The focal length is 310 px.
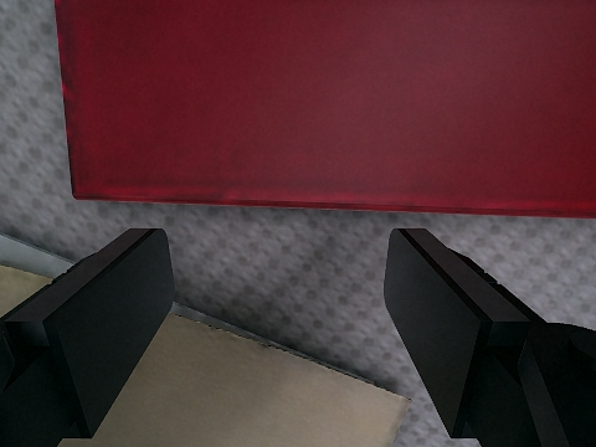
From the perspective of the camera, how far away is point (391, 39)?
10.3 cm

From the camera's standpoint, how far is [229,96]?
0.104 metres

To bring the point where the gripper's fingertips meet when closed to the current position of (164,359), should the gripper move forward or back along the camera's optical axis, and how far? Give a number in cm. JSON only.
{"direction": "forward", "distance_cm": 4.7}

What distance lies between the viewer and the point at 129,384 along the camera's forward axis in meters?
0.125

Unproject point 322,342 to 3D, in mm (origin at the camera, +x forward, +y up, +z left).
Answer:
(136, -51, -10)

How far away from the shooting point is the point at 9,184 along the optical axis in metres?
0.120

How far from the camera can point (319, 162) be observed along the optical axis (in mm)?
109

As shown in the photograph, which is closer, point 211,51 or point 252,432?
point 211,51

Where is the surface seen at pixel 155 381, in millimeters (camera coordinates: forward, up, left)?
(125, -64, 57)

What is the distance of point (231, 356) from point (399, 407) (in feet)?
0.237

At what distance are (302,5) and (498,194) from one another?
93 mm

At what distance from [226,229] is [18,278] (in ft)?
0.261

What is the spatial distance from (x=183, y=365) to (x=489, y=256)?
132 mm

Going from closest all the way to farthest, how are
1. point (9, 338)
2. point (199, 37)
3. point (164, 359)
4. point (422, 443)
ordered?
point (9, 338), point (199, 37), point (164, 359), point (422, 443)

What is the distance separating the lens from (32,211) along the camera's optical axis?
0.400 ft

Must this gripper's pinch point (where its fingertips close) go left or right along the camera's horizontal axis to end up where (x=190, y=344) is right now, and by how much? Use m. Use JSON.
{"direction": "left", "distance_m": 0.038}

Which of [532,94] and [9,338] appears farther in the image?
[532,94]

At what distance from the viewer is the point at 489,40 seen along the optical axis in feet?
0.340

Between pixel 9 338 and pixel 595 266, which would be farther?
pixel 595 266

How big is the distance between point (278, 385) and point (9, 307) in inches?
4.28

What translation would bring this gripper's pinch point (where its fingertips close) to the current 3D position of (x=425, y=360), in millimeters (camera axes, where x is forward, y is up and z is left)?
(-19, -14, -28)

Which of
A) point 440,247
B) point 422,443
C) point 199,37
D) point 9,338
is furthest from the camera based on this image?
point 422,443

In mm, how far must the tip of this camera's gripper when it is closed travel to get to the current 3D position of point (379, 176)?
55

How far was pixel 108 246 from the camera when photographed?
0.062 m

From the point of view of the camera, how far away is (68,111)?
0.104m

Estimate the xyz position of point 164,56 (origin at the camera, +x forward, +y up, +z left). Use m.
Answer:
(0.102, 0.055, 0.044)

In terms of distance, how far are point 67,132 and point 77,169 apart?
0.013 metres
